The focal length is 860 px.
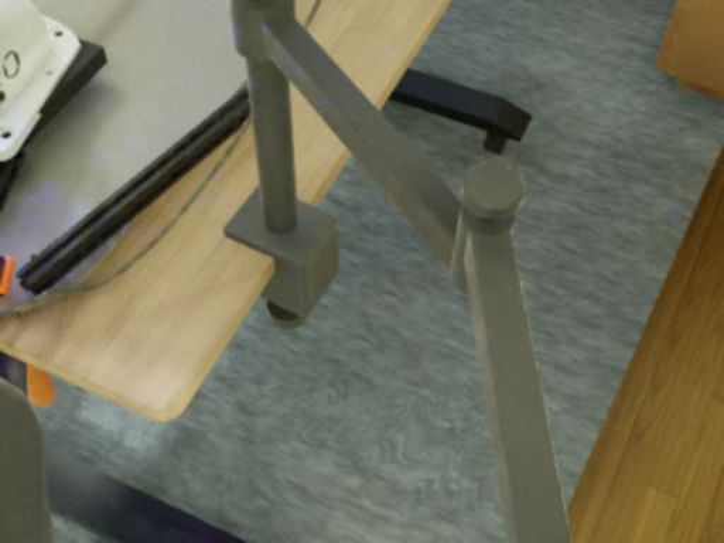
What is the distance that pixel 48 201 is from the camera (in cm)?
73.3

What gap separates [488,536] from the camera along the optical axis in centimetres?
134.0

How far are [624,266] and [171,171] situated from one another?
114.3 centimetres

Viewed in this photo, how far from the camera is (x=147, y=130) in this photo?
784mm

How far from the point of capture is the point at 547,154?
5.999 feet

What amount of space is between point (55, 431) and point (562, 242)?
99.2 cm

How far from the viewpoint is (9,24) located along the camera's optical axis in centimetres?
71.6

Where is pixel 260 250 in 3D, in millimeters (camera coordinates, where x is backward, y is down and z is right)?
(-709, -17, -83)

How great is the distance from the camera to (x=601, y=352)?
154.2 cm

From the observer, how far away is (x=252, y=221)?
2.356 ft

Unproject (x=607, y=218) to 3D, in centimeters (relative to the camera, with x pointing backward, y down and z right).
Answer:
(-172.8, -10.6, 49.2)

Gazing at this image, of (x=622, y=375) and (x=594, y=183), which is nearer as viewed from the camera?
(x=622, y=375)

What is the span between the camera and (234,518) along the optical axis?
1349 mm

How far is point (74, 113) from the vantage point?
796mm

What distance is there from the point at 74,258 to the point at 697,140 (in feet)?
5.046

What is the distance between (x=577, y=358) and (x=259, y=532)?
63.0cm

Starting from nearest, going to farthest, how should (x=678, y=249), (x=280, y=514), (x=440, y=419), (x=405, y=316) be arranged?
(x=280, y=514) → (x=440, y=419) → (x=405, y=316) → (x=678, y=249)

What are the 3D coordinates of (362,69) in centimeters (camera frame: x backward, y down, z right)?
(-84.7, -19.8, 0.1)

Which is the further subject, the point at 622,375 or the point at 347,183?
the point at 347,183

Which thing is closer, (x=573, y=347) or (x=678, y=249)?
(x=573, y=347)

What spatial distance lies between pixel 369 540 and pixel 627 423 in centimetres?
48.6

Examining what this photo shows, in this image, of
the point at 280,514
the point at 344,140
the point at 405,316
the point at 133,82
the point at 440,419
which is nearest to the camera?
the point at 344,140

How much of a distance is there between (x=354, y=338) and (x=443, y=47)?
83.3 centimetres
